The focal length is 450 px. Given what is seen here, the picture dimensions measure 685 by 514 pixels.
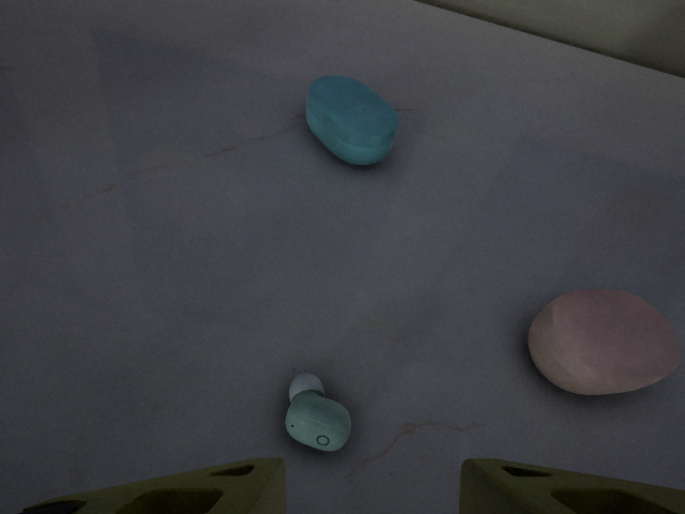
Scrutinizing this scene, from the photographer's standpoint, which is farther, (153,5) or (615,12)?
(615,12)

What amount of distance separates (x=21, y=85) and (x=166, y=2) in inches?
5.64

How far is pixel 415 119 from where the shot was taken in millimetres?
307

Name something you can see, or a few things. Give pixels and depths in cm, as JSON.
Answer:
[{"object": "mint earbud", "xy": [324, 417], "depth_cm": 14.4}, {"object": "pink charging case", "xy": [628, 334], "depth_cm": 18.0}, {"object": "blue charging case", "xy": [348, 102], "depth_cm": 24.7}]

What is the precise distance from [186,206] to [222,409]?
99mm

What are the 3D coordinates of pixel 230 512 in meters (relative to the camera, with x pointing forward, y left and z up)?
(0.051, 0.013, -0.029)

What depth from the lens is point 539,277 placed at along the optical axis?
232 mm

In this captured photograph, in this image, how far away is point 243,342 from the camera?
17.2 cm

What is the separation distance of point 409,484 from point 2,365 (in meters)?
0.139

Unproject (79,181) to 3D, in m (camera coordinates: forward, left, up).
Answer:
(0.205, 0.119, 0.034)

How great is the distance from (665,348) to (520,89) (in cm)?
26.4

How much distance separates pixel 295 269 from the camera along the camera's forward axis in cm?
20.0

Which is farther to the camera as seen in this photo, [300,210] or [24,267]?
[300,210]

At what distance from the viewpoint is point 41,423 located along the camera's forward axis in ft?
0.455

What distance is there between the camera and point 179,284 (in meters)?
0.182

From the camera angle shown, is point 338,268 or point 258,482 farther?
point 338,268

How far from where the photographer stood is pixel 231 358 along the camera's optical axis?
0.166 m

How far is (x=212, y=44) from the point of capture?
1.021 feet
